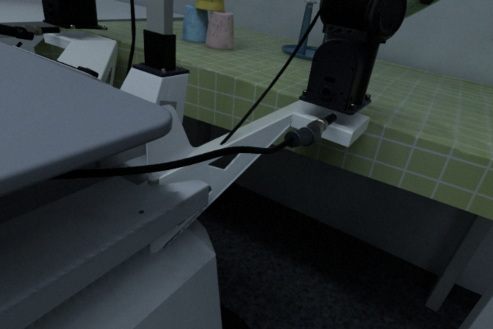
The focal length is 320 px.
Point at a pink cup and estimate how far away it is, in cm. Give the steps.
Position in the image: (217, 34)
Edges: (207, 29), (233, 31)
Size in pixels = sqrt((233 - 207)^2 + (31 - 29)^2) = 26 px
Real size ≈ 6.6 cm
Depth = focal length * real size / size in pixels = 320 * 6.6 / 26 = 81.2 cm
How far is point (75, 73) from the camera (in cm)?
30.9
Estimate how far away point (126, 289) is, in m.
0.416
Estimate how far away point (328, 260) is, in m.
1.291
